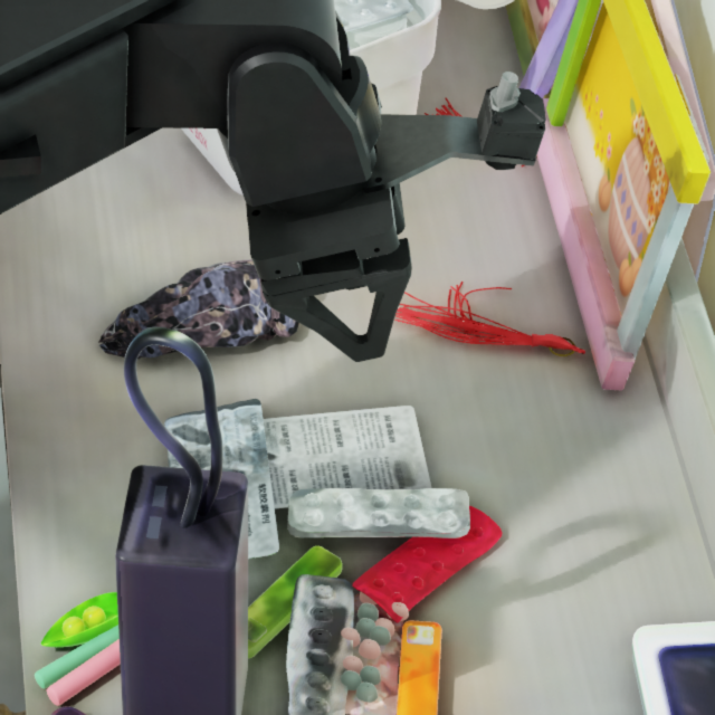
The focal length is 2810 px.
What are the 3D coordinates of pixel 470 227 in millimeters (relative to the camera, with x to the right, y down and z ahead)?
(61, -70, 1519)

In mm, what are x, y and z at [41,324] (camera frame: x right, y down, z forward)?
(-164, -17, 1457)

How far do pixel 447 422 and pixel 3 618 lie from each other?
123.8 centimetres

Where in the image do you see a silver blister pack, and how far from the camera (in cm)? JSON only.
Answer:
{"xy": [311, 625], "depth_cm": 130.6}

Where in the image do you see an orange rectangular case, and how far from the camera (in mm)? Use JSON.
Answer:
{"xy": [418, 644], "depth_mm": 1299}

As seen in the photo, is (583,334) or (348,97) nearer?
(348,97)

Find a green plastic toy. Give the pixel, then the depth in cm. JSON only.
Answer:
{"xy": [75, 625], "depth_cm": 129.7}

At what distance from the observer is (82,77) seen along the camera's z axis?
3.762 ft

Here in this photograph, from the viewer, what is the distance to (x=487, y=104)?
1.25 meters

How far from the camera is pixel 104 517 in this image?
1.36 m

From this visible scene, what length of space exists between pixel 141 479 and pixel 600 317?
32.4 cm

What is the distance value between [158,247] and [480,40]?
0.26 metres

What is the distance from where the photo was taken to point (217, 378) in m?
1.43

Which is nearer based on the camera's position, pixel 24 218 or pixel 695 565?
pixel 695 565

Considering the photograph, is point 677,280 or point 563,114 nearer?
point 677,280

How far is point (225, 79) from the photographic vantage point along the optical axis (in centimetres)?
119.0

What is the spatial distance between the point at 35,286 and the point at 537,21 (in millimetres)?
342

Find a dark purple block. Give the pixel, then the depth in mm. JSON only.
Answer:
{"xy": [184, 601], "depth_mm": 1190}

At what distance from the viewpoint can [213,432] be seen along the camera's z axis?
115.4cm

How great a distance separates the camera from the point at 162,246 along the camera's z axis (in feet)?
4.93

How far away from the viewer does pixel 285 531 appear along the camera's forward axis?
1360 mm

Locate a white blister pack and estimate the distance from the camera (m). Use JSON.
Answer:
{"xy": [377, 514], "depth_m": 1.344}

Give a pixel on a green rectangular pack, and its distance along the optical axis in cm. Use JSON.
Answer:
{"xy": [273, 617], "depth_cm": 130.7}
